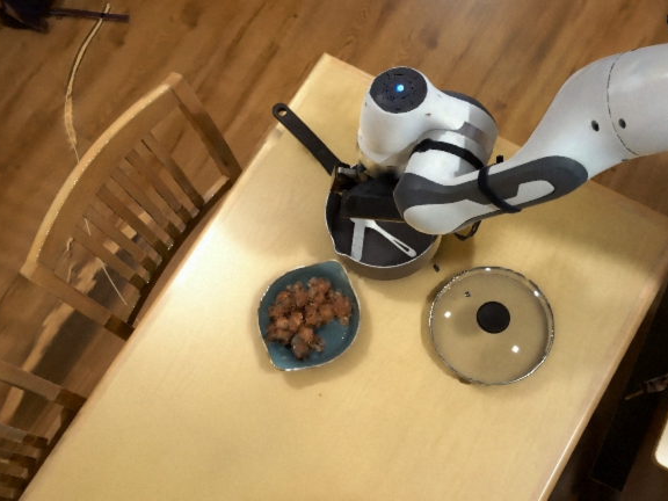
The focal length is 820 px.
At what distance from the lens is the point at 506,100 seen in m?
2.410

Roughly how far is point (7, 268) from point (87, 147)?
1.433 feet

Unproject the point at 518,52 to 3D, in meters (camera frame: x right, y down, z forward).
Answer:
(0.551, -0.590, 2.457)

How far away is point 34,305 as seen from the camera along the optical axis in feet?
7.671

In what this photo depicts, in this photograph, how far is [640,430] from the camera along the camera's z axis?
1990mm

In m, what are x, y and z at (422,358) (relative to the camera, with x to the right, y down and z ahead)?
(0.152, 0.187, 1.410)

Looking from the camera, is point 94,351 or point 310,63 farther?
point 310,63

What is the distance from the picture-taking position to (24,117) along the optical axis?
100.28 inches

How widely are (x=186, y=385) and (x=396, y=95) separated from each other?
0.694m

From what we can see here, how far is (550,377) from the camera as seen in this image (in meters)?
1.381

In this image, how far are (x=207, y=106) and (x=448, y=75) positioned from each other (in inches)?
29.02

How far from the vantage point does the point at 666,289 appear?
6.881ft

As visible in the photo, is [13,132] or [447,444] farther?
[13,132]

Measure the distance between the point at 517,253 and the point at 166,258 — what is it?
0.786 metres

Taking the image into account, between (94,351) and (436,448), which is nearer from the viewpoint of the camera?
(436,448)

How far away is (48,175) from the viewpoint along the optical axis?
247.2 centimetres

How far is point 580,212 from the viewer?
4.820 ft

